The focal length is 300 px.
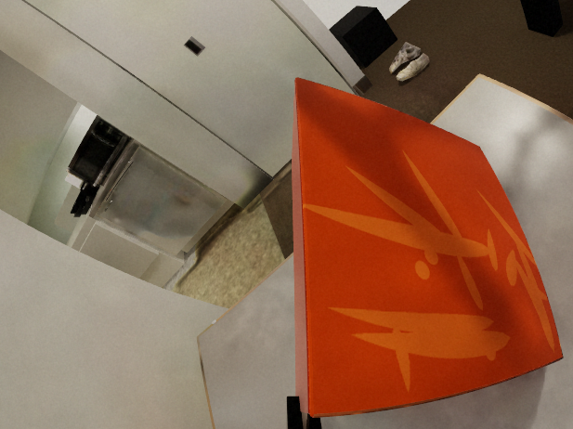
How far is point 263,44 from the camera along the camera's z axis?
1.491 m

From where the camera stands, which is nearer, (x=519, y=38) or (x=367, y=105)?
(x=367, y=105)

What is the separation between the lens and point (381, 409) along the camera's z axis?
0.300 feet

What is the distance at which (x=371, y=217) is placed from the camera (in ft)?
0.479

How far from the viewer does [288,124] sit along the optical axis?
1.855 m

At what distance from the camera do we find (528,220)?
0.274 meters

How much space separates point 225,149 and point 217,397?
1.578 m

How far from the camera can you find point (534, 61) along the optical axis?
3.394 ft

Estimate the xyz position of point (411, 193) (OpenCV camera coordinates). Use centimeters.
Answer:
(7.5, -1.2, 16.9)

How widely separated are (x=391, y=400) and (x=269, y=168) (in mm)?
1969

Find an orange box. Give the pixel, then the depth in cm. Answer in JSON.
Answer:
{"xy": [381, 293], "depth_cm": 12.1}

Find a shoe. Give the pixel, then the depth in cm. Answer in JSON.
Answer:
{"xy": [395, 65], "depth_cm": 168.2}

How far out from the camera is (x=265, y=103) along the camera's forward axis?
1.723 meters

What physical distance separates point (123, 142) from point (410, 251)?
1985 millimetres

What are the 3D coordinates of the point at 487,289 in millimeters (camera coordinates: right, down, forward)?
(116, 43, 144)

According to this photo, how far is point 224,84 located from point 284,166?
2.352 feet

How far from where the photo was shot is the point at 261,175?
2.033 m

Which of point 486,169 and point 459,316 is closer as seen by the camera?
point 459,316

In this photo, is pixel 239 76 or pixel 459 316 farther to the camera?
pixel 239 76
